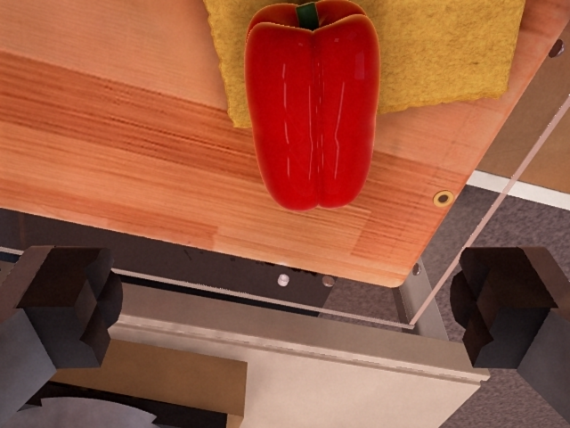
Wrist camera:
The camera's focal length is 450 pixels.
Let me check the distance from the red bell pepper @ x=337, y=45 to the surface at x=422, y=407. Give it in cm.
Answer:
37.0 centimetres.
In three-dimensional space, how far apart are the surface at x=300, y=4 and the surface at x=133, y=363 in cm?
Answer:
27.5 centimetres.
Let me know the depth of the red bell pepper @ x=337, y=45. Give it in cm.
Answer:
12.6 centimetres.
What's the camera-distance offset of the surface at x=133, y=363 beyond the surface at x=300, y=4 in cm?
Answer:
17.0 centimetres.
